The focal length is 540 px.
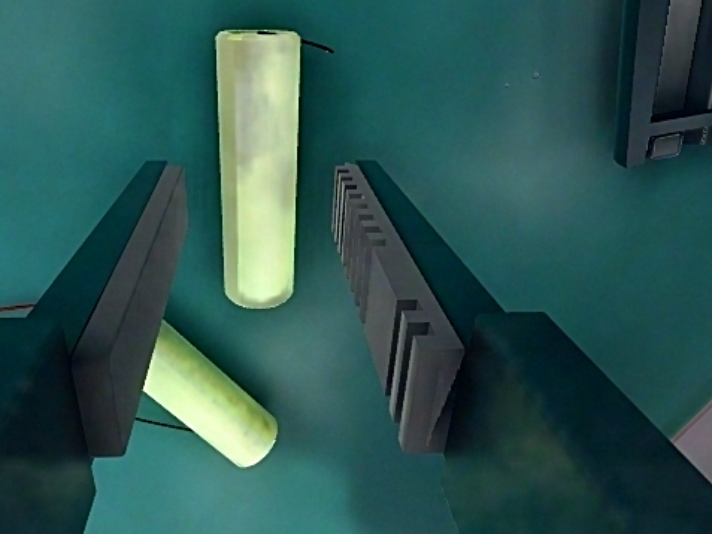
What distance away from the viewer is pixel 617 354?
5.81 inches

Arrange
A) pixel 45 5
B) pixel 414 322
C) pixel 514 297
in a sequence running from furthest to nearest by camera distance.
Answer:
pixel 514 297
pixel 45 5
pixel 414 322

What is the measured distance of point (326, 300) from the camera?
0.13 meters

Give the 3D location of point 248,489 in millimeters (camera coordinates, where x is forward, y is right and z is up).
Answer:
(151, -31, -63)

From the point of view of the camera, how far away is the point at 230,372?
131 mm

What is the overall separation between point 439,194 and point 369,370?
0.05 meters

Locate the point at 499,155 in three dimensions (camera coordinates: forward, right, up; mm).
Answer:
(117, 29, 23)

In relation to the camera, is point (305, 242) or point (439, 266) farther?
point (305, 242)

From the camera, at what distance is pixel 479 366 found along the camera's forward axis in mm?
44

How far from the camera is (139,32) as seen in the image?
93 millimetres

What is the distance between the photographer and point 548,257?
0.428 feet

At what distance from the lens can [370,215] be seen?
7.3 centimetres

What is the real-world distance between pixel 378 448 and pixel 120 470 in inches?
2.79

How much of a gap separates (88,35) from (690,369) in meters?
0.16

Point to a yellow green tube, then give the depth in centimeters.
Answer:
[242,73], 8.6 centimeters

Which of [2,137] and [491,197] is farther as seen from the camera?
[491,197]

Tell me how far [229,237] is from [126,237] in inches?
1.62

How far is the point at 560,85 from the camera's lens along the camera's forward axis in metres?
0.11
